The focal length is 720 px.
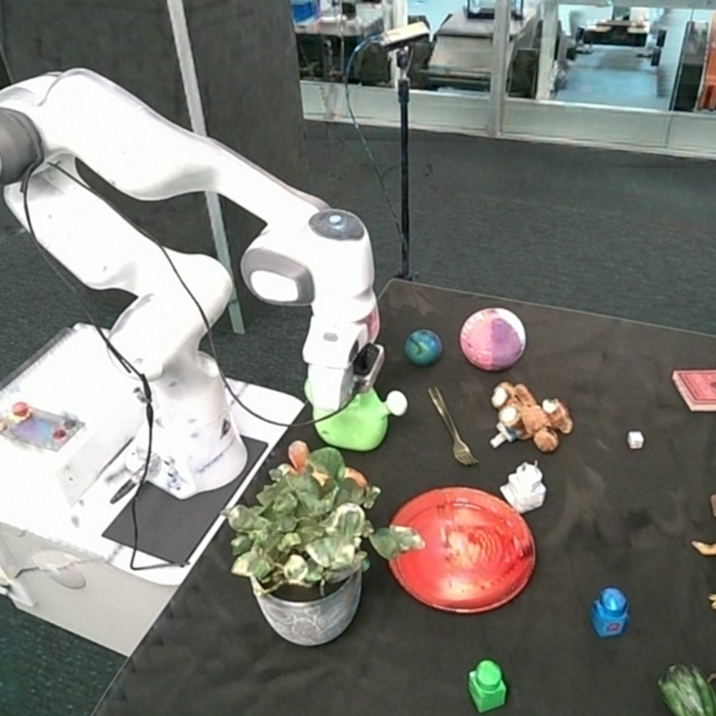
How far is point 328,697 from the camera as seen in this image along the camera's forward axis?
0.844m

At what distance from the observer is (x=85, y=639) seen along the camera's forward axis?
5.026 ft

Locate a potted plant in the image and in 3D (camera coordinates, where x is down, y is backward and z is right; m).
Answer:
[319,606], at (0.274, -0.797, -0.043)

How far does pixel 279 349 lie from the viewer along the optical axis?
89.27 inches

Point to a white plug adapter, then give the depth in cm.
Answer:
(529, 477), 102.7 cm

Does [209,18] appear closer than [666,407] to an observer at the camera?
No

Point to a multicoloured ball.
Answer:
(489, 337)

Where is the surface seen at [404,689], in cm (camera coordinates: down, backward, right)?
(38.8, -84.6, 5.4)

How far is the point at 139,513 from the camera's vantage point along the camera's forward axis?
1.243 metres

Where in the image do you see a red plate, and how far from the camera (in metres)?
[465, 577], 0.954 metres

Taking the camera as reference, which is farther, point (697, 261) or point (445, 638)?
point (697, 261)

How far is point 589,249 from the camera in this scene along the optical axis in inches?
103.15

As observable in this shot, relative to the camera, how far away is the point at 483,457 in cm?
112.0

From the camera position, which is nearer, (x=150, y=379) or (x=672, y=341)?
(x=150, y=379)

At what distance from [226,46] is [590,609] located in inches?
65.86

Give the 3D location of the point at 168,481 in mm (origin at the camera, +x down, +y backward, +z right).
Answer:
(219, -1285, -338)

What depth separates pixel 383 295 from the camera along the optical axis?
147.8 centimetres

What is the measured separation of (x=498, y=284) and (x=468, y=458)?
4.800ft

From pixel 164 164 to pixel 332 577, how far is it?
1.805 feet

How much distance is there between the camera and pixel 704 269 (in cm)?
247.8

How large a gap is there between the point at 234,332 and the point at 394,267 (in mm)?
636
